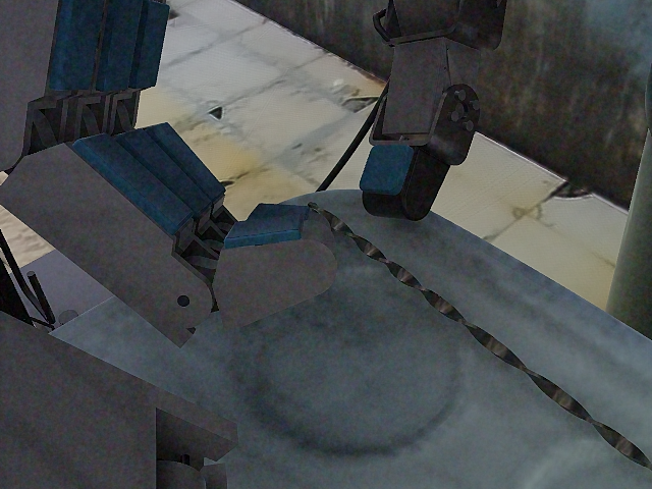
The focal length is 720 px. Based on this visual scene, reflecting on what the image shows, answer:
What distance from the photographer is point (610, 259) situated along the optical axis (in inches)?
64.12

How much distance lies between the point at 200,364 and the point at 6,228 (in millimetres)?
1681

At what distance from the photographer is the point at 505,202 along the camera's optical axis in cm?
177.2

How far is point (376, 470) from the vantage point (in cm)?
20.7

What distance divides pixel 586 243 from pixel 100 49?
161.7 cm

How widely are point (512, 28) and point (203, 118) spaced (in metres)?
0.88

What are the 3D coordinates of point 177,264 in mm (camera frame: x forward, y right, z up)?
(169, -35, -5)

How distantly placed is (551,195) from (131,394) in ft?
5.88

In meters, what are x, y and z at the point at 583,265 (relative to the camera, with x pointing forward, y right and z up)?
(1.617, 0.579, -0.047)

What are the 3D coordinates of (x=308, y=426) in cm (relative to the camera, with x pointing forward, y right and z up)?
(22.1, -0.5, -5.6)

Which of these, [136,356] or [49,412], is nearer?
[49,412]

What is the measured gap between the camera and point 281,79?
7.165 ft

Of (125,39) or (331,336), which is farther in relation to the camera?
(331,336)

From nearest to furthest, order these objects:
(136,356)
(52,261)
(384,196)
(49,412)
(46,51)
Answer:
(49,412), (46,51), (136,356), (384,196), (52,261)

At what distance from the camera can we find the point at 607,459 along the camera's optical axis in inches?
8.31

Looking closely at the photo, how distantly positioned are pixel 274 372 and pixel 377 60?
2.00m

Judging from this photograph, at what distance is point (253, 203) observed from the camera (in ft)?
5.87

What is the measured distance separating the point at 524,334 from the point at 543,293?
0.02 metres

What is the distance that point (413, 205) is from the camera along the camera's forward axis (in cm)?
25.6

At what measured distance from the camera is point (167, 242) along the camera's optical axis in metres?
0.17

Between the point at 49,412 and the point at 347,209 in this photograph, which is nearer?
the point at 49,412

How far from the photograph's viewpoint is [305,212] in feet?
0.79

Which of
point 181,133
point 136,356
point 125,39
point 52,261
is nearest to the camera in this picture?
point 125,39
